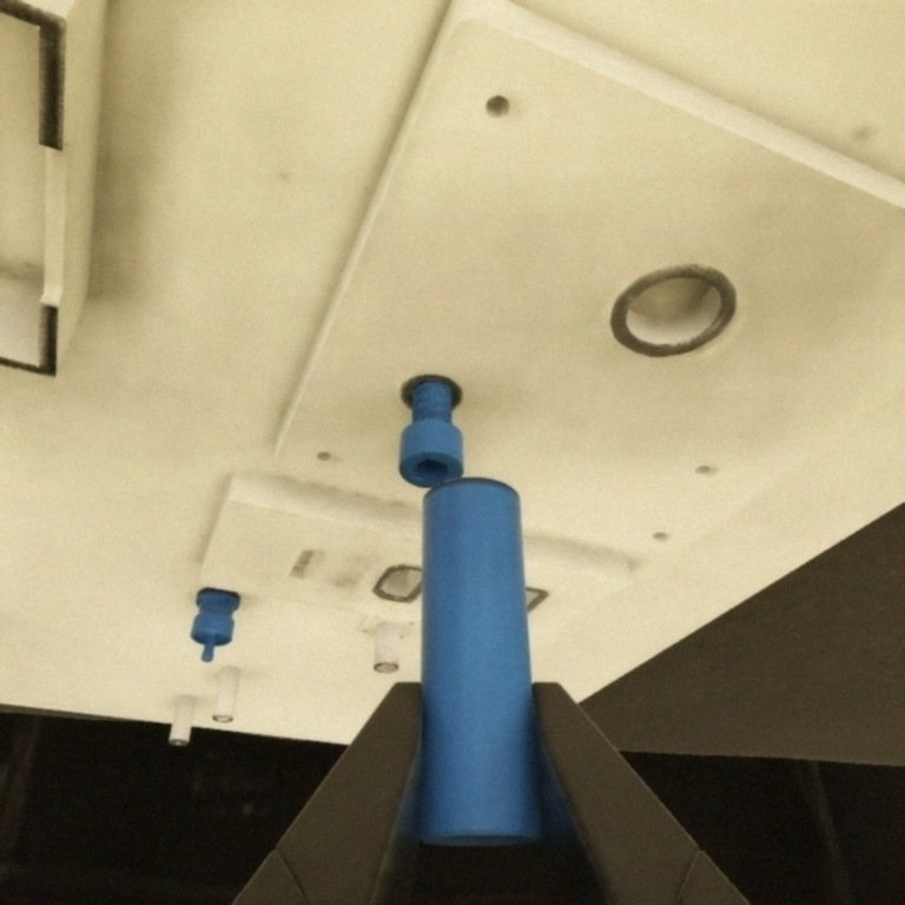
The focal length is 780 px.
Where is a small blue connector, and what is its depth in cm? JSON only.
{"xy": [218, 602], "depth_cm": 24.4}
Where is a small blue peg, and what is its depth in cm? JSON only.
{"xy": [438, 460], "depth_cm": 14.5}
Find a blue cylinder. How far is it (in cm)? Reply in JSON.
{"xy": [462, 752], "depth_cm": 9.8}
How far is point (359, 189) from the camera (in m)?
0.131
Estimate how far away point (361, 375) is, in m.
0.155
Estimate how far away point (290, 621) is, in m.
0.267
